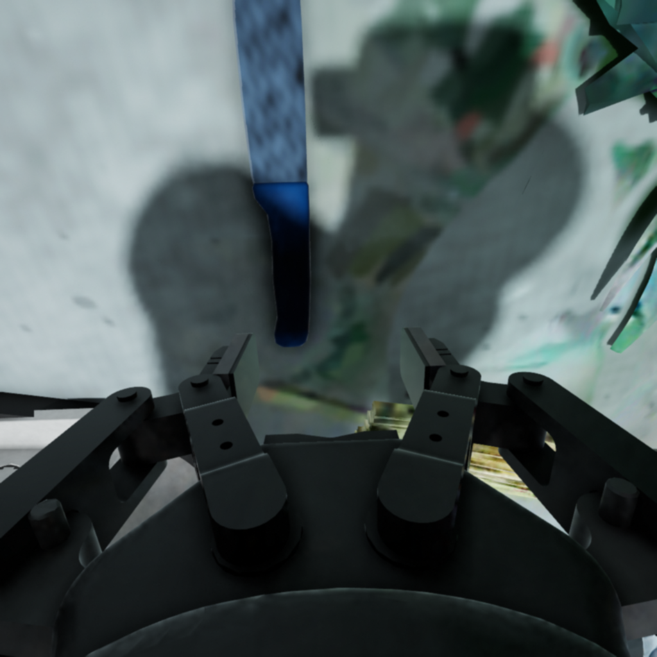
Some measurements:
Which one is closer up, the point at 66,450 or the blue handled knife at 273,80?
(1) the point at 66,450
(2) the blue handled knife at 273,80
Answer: 1
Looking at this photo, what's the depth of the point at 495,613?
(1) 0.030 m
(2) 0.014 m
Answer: 1
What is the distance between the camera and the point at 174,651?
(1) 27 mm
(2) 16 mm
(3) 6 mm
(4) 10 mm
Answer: 1
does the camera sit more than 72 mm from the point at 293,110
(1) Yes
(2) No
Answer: 1
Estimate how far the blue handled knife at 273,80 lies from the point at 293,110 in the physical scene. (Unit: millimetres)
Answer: 14 mm
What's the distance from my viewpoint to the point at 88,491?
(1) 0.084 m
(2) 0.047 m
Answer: 1
